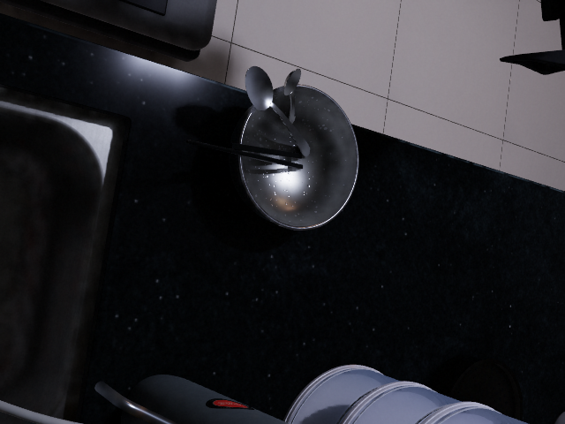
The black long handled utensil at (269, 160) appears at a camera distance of 30.7 inches.
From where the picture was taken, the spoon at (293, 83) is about 30.4 inches away.
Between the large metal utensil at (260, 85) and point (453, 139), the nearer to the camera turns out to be the large metal utensil at (260, 85).
